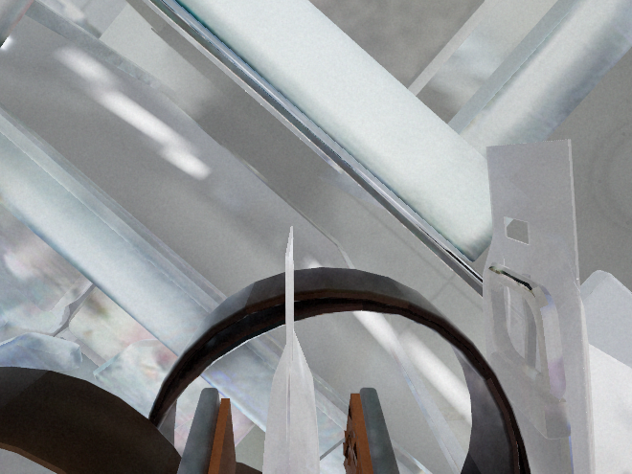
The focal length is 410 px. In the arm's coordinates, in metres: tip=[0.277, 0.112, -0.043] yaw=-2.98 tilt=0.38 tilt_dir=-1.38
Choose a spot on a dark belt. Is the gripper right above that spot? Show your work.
Dark belt: at (523, 332)
Spot straight below the gripper: (291, 356)
Error right in the picture ≈ 0.077 m
Error up in the picture ≈ 0.009 m
Picture right, in the arm's axes = (cos(yaw), sin(yaw)) = (cos(-2.98), sin(-2.98)) = (-0.987, -0.161)
Picture up, in the arm's axes = (-sin(yaw), cos(yaw)) = (0.161, -0.987)
Move = error right × picture right + error up × picture up = 0.077 × (-0.987, -0.161) + 0.009 × (0.161, -0.987) = (-0.075, -0.021) m
Target = tip + move = (0.277, 0.112) + (-0.075, -0.021) = (0.202, 0.091) m
Length of the move = √((-0.075)² + (-0.021)²) = 0.078 m
Lined up (within 0.02 m)? 0.078 ≥ 0.02, so no
